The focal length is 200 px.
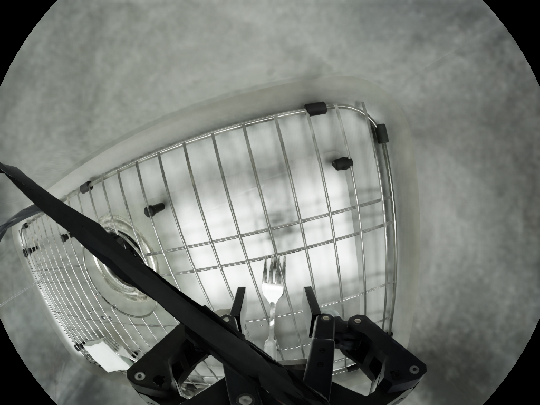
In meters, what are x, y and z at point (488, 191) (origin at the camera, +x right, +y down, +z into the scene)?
(0.142, -0.007, 0.076)

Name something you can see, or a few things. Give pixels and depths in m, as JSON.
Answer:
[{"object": "sink grid", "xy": [379, 130], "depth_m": 0.157}, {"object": "fork", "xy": [275, 291], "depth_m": 0.184}]

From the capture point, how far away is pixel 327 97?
163 mm

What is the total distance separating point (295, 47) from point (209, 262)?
21.1cm

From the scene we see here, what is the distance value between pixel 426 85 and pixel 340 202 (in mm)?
135

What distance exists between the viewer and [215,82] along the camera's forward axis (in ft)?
0.37

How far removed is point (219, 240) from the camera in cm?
17.6

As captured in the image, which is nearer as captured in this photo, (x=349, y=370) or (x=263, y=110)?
(x=263, y=110)

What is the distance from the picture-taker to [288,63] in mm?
108

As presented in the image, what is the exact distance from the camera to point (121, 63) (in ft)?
0.19

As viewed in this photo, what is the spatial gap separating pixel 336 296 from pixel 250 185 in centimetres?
16.1

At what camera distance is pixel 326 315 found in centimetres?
10.6

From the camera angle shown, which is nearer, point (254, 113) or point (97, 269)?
point (254, 113)

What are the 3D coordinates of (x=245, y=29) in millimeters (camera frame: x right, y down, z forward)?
(-11, -78, 68)

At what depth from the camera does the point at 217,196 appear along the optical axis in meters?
0.20

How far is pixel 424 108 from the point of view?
0.375ft

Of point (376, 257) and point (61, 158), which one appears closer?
point (61, 158)

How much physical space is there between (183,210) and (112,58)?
0.17m
